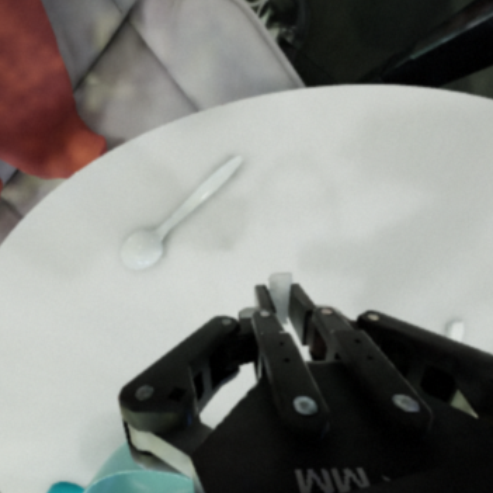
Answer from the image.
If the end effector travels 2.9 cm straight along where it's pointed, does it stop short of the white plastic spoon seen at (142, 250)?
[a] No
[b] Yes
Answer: b
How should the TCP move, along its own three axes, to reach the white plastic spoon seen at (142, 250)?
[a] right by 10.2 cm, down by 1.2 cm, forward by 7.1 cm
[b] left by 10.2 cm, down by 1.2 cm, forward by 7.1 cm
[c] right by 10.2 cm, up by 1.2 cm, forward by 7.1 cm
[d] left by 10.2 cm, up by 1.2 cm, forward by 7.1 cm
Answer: d
